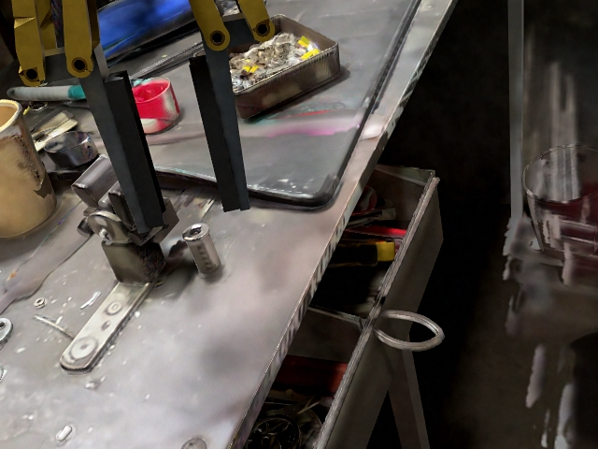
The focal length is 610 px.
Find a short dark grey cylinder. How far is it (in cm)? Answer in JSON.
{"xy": [66, 151], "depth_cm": 46.0}
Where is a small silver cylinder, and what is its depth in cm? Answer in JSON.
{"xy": [207, 260], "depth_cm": 35.2}
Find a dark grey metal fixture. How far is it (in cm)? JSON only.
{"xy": [125, 254], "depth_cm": 34.5}
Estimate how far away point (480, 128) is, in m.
1.68
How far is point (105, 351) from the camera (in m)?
0.33
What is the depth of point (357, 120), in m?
0.43
